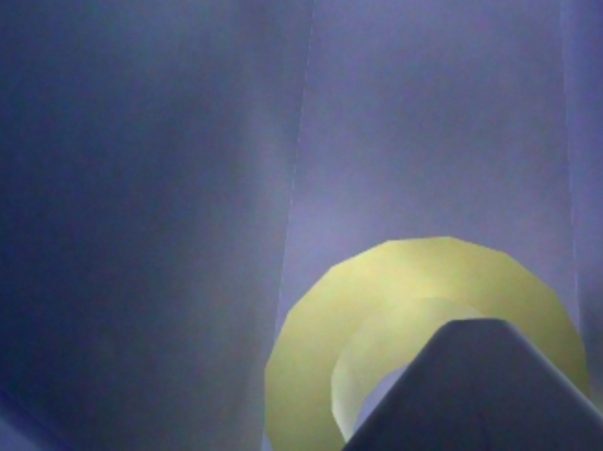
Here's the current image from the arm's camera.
TCP correction for pixel column 232, row 285 (mm; count right and up as positive): -17, 1
Euclidean distance to pixel column 383, row 341 from fingertips (mm): 22
pixel column 232, row 285 depth value (mm): 95
